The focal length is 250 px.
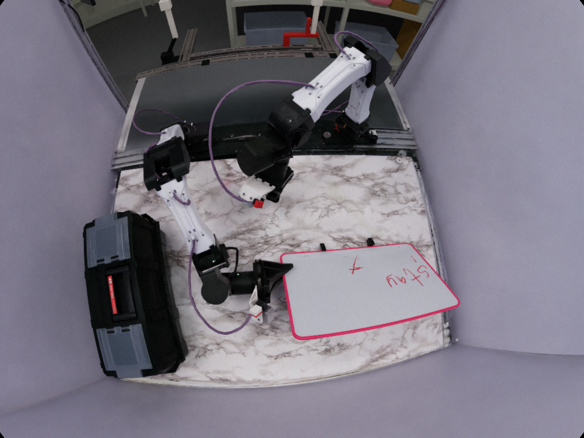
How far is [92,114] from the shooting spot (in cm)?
62.0

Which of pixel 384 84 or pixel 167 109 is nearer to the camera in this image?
pixel 167 109

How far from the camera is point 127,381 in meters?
0.561

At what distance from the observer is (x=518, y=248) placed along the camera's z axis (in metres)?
0.454

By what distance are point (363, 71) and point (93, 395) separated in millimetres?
1036

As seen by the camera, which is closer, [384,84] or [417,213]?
[417,213]

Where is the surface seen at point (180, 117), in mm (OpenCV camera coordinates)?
(-434, -394, 849)

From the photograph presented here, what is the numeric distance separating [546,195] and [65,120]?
129.8 cm

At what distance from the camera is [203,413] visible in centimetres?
42.8

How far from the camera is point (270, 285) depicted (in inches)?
21.54

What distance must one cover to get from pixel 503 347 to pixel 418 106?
90.0 centimetres

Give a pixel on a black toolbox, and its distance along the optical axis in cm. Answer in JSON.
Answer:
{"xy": [128, 243], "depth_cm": 49.4}

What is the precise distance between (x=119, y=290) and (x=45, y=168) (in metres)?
0.396

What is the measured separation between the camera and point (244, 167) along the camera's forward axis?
499 millimetres

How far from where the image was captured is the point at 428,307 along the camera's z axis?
1.600 ft

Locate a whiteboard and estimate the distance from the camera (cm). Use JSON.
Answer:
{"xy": [331, 288], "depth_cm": 56.4}

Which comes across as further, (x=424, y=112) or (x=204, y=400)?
(x=424, y=112)

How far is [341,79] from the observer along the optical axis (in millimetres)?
430

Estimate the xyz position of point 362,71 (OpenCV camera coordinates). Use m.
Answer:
(0.145, -0.304, 0.436)
